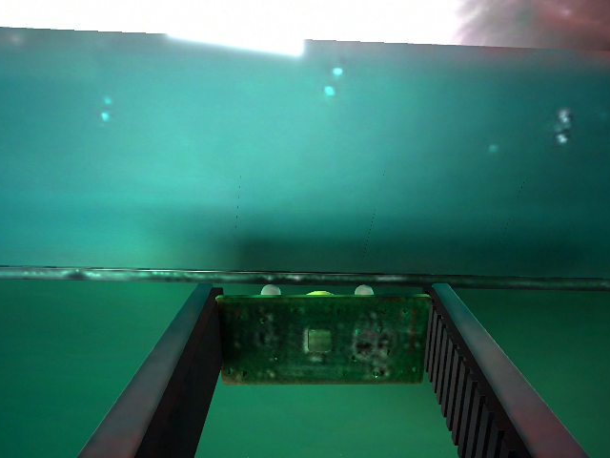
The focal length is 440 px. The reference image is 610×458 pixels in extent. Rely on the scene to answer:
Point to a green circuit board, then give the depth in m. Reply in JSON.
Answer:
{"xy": [319, 327], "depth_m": 0.120}

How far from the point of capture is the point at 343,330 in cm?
12.0

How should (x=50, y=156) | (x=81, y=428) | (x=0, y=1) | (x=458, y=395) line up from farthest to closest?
(x=81, y=428) → (x=50, y=156) → (x=0, y=1) → (x=458, y=395)

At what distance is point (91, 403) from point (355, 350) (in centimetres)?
15.5

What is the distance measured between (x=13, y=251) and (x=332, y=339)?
131mm

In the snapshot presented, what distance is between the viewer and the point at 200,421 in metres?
0.10

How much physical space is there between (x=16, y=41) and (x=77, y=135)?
0.03 m

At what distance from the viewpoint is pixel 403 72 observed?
0.461 ft

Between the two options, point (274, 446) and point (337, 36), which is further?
point (274, 446)

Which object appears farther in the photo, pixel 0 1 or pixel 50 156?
pixel 50 156

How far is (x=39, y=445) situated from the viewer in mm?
227

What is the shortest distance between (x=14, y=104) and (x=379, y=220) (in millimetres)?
130

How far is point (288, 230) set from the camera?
0.17 meters

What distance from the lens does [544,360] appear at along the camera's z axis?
19.8cm

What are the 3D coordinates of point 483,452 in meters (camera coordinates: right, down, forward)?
(0.033, 0.041, 0.081)

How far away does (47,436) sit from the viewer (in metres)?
0.22

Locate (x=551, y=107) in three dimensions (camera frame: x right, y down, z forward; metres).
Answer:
(0.081, -0.040, 0.145)

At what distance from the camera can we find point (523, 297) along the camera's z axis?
0.602ft
